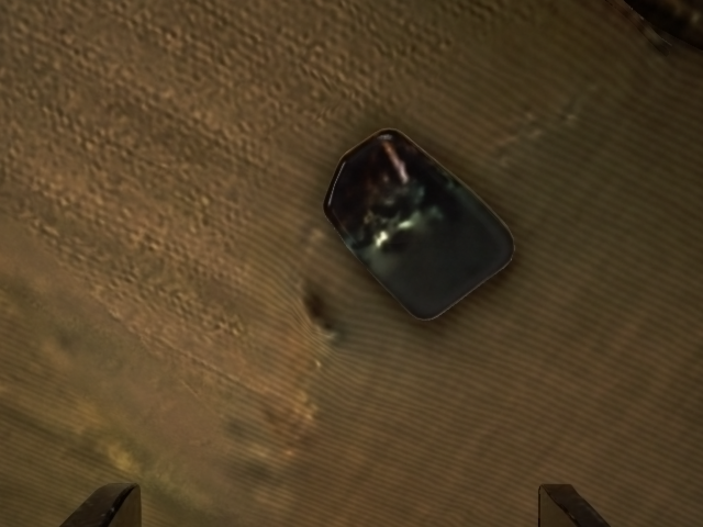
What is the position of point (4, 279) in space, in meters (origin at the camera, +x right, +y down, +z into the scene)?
(-0.157, 0.007, 0.275)

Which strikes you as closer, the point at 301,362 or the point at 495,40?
the point at 495,40

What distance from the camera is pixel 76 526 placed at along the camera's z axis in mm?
107

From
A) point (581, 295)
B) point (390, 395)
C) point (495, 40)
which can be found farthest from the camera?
point (390, 395)

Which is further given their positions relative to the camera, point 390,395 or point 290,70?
point 390,395

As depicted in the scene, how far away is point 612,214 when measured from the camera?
24.8 centimetres

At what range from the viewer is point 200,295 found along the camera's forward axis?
27.0 centimetres

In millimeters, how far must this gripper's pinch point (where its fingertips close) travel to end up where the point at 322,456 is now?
159

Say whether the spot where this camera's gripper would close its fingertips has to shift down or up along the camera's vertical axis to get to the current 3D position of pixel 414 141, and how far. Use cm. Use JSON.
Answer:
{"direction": "up", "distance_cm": 10.5}

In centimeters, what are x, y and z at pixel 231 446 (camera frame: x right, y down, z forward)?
(-5.9, 9.0, 29.7)

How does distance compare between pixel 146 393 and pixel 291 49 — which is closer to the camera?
pixel 291 49

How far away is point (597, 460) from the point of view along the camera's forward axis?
0.962 feet

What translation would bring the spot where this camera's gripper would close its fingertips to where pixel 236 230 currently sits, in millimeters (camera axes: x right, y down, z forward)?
(-47, -70, 118)

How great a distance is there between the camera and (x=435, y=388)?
0.28 meters

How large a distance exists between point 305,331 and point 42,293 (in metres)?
0.12

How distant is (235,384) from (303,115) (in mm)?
129

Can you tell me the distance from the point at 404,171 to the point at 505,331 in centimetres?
8.9

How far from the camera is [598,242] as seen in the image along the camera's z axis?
0.25m

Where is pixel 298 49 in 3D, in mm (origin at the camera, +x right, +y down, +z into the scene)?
(-21, -83, 235)

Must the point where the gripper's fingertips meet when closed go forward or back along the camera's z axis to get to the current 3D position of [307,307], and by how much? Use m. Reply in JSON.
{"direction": "forward", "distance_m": 0.131}

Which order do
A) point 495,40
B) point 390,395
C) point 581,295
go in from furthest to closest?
point 390,395 > point 581,295 > point 495,40

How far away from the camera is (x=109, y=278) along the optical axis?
26.8 cm

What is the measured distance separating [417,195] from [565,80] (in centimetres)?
7.1

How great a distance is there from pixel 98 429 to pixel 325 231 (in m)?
0.16

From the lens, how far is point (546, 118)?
0.24 meters

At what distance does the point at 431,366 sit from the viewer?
10.91 inches

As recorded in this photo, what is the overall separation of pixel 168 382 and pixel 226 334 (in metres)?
0.04
